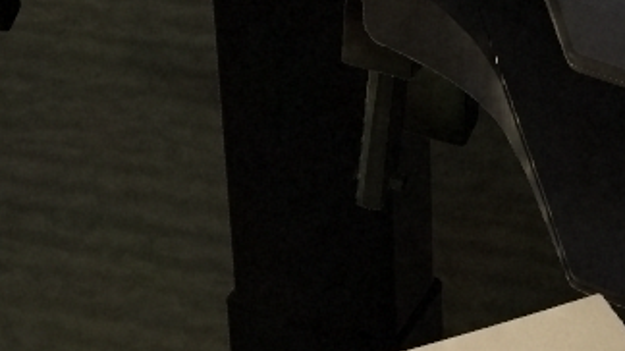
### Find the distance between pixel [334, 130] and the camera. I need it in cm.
Around 103.1 cm.

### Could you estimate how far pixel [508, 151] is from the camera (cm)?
About 182.1 cm.

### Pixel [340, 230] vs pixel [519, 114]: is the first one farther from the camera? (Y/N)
Y

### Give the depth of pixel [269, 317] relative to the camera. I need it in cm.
Approximately 110.6 cm.

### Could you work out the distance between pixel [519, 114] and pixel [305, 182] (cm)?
Around 55.6 cm, point to point.

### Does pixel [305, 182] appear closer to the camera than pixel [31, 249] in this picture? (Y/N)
Y

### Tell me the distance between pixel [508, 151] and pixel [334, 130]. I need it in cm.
Around 79.9 cm.

